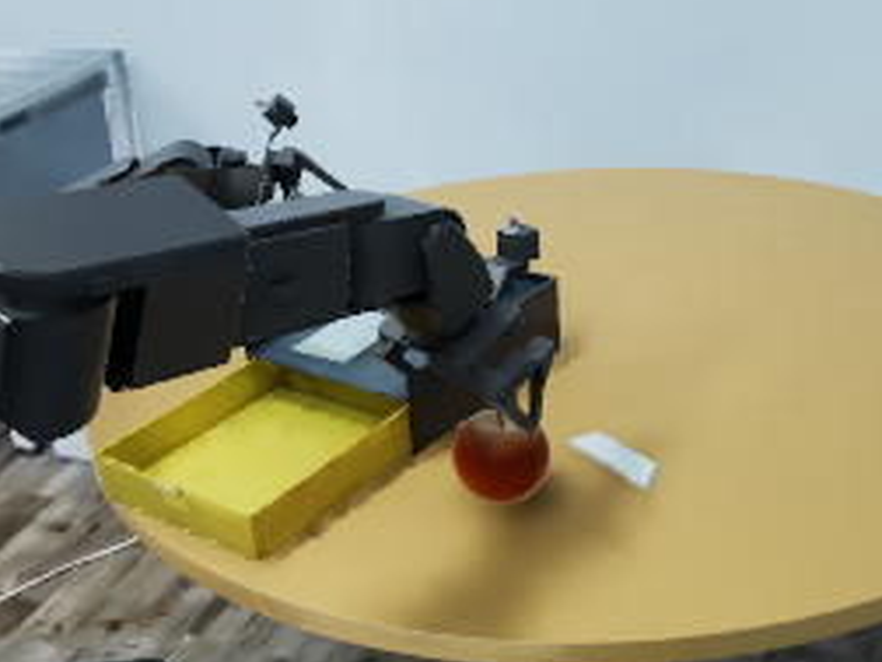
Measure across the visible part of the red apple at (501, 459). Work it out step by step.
Actual span ≈ 8.0 cm
Opposite edges: (455, 440), (545, 478)
Span in pixels = √((545 − 455)² + (478 − 440)²) = 98 px
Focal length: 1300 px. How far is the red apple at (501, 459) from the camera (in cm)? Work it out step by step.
Depth = focal length × actual span ÷ span in pixels = 1300 × 8.0 ÷ 98 = 106.1 cm
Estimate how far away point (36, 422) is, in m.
0.725
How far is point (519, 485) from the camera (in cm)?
106.3
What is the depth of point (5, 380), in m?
0.700
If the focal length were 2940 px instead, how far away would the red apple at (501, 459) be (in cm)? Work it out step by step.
Depth = focal length × actual span ÷ span in pixels = 2940 × 8.0 ÷ 98 = 240.0 cm
